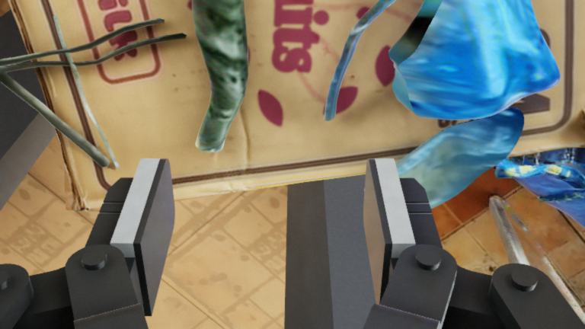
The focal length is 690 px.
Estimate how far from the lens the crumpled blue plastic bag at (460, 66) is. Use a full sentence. The range from the camera to the crumpled blue plastic bag at (460, 66) is 11.3 inches.
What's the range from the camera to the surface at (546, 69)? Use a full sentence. Looking through the camera, the surface at (546, 69) is about 11.2 inches away.
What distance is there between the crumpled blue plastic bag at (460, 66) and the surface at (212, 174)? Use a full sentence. The Euclidean distance from the crumpled blue plastic bag at (460, 66) to the surface at (212, 174) measures 5.5 inches.
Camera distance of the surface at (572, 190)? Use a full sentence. The camera is separated from the surface at (572, 190) by 49.6 inches.
